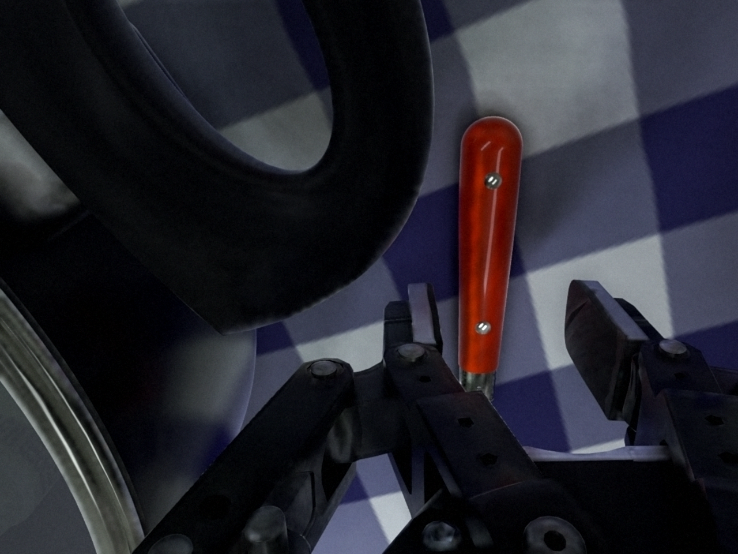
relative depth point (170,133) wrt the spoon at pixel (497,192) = -9.9 cm
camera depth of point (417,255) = 19.7 cm
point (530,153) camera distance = 17.8 cm
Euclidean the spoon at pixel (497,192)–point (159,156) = 11.8 cm
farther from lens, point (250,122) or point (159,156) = point (250,122)
